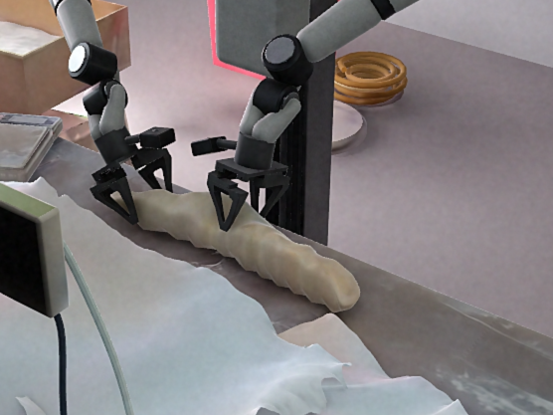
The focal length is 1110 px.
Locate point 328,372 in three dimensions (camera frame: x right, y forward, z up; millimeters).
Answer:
(63, 1342, -199)

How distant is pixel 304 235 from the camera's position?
93.14 inches

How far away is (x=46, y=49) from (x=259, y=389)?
5.195 feet

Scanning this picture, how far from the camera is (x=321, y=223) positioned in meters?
2.410

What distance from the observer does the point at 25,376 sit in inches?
52.18

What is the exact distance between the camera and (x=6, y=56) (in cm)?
265.2

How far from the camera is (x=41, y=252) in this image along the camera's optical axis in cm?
76.6

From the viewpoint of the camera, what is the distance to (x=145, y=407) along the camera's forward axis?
51.23 inches

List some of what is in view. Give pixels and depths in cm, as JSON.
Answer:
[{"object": "beige dough strip", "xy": [169, 215], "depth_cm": 172.2}, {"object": "rectangular panel", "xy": [25, 265], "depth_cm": 78.4}]

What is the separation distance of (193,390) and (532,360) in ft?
1.594

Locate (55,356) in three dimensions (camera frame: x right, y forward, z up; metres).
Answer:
(-0.268, 1.351, -0.181)

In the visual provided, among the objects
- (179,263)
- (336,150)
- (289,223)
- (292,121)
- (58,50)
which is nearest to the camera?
(179,263)

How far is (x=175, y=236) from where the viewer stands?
175.9 cm

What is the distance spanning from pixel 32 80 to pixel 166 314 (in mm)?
1380

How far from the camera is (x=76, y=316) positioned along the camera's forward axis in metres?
1.420

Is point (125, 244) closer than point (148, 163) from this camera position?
Yes

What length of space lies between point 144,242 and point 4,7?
5.277 ft
